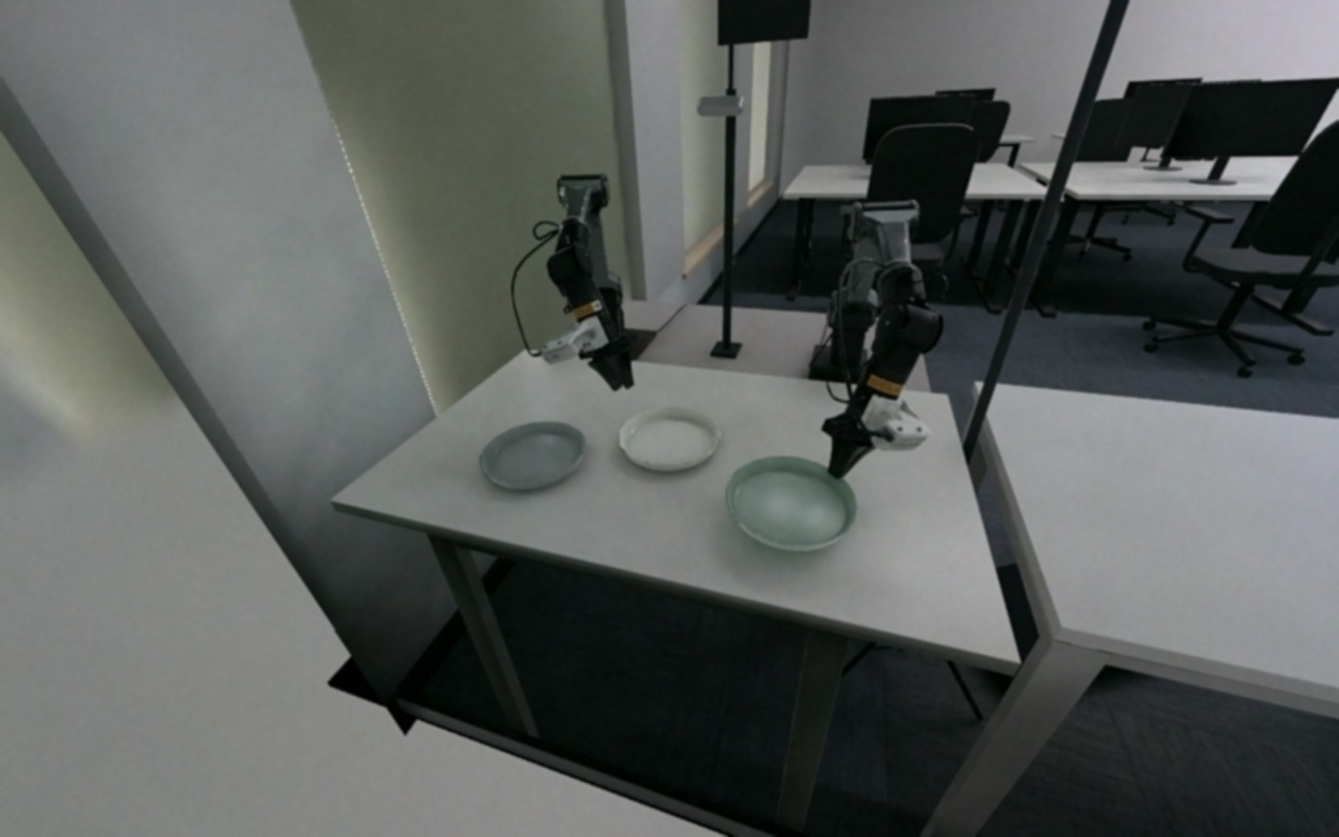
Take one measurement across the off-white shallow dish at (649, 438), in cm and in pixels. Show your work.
Physical size ≈ 18.3 cm
Edges: (618, 438), (718, 438)
Size in the image = 718 - 618 = 100 px
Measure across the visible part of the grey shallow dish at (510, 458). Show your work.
Physical size ≈ 18.4 cm
Edges: (481, 468), (585, 442)
Size in the image = sqrt((585 - 481)^2 + (468 - 442)^2) = 107 px
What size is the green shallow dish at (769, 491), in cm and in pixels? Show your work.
Physical size ≈ 18.4 cm
Edges: (727, 503), (857, 503)
Size in the image = 857 - 727 = 130 px
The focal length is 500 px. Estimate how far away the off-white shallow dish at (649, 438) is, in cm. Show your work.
Depth = focal length * physical size / size in the image = 500 * 18.3 / 100 = 91.5 cm
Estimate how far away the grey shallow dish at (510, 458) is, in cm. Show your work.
Depth = focal length * physical size / size in the image = 500 * 18.4 / 107 = 86.0 cm
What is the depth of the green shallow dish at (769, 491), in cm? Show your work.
Depth = focal length * physical size / size in the image = 500 * 18.4 / 130 = 70.8 cm
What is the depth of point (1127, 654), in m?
0.564
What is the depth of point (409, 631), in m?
1.259
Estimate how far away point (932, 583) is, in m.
0.634
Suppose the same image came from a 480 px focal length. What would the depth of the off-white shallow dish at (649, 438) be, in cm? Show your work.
Depth = focal length * physical size / size in the image = 480 * 18.3 / 100 = 87.8 cm
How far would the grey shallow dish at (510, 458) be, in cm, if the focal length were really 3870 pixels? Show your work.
Depth = focal length * physical size / size in the image = 3870 * 18.4 / 107 = 665.5 cm
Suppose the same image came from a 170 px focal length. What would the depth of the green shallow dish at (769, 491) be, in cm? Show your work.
Depth = focal length * physical size / size in the image = 170 * 18.4 / 130 = 24.1 cm
